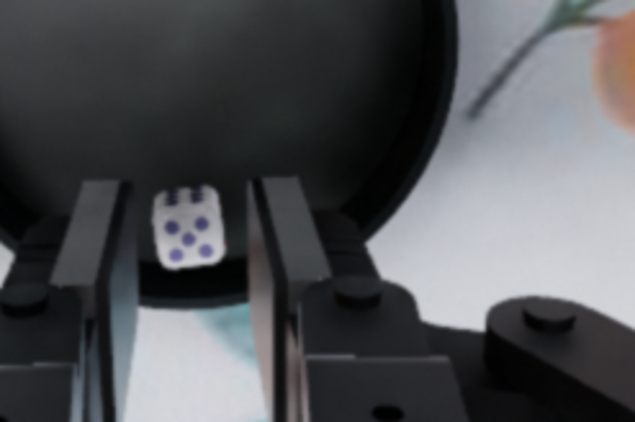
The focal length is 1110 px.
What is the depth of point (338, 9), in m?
0.18
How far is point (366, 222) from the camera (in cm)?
18.0
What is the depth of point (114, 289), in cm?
12.7
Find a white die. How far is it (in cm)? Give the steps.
Position in the image: (181, 243)
Endpoints: (182, 187), (193, 264)
Apparent size = sqrt((193 - 182)^2 + (264 - 187)^2) = 78 px
Actual size ≈ 1.3 cm
Depth = focal length * actual size / apparent size = 1110 * 1.3 / 78 = 18.5 cm
